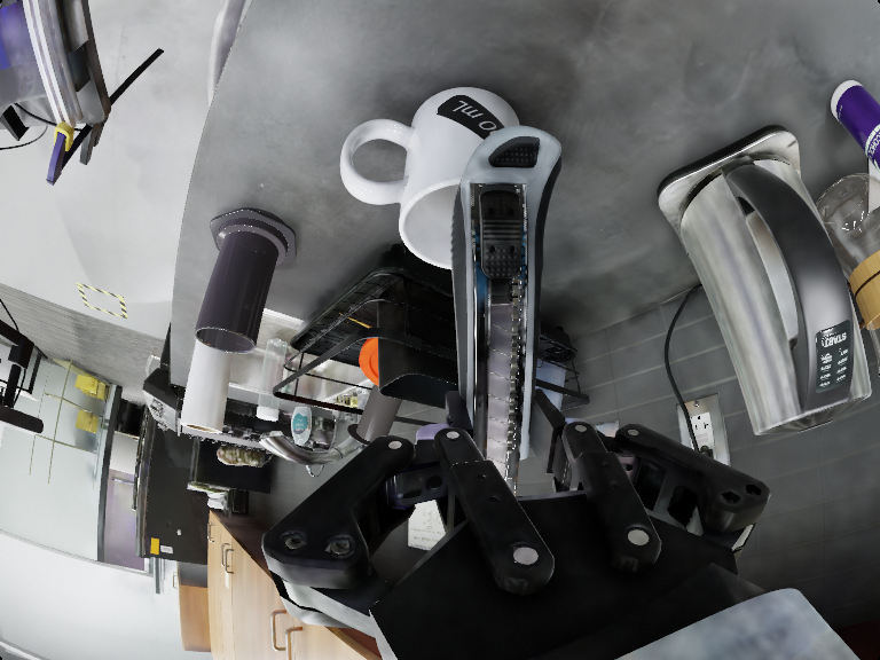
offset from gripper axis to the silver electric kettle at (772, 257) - right: 0.229 m, then up: 0.078 m
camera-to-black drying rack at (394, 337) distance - 0.324 m
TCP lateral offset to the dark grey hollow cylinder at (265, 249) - left: 0.187 m
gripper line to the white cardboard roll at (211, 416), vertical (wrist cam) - down: 0.109 m
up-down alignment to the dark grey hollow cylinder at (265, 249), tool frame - up: 0.069 m
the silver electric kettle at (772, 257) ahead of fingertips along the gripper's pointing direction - 0.046 m
